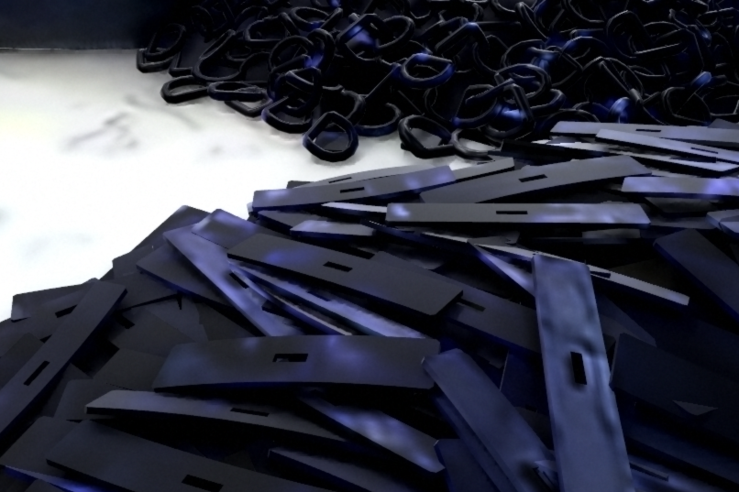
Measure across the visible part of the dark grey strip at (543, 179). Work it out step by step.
Real span: about 9.7 cm
Opposite edges: (420, 200), (639, 163)
Span in pixels = sqrt((639 - 420)^2 + (200 - 163)^2) = 222 px
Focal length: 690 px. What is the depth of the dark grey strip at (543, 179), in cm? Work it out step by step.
Depth = focal length * real span / span in pixels = 690 * 9.7 / 222 = 30.1 cm
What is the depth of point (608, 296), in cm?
23.5
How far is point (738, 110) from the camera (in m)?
0.41
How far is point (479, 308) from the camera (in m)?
0.23
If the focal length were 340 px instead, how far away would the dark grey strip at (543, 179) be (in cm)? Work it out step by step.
Depth = focal length * real span / span in pixels = 340 * 9.7 / 222 = 14.9 cm
